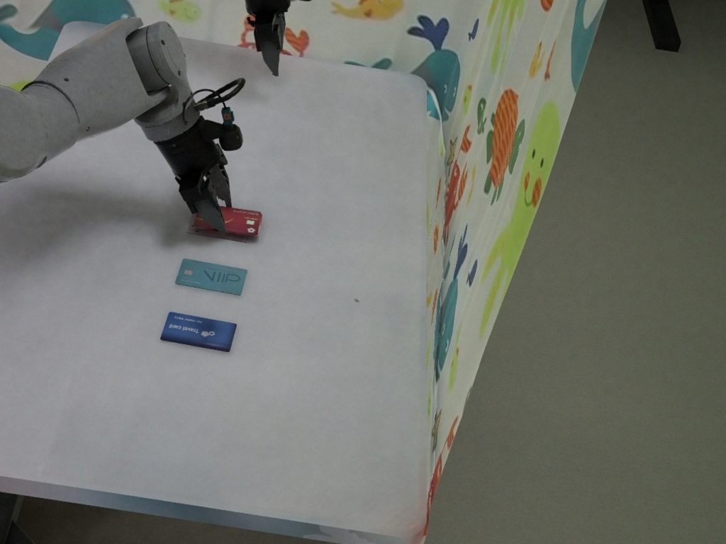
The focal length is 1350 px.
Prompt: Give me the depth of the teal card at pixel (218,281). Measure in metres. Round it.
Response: 1.7 meters

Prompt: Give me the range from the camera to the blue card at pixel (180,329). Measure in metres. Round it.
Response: 1.7 meters

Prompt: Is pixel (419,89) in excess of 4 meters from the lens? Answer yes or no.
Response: no

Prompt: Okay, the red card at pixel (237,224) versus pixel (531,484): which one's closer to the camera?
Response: the red card at pixel (237,224)

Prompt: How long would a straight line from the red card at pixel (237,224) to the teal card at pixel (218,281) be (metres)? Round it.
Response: 0.1 meters

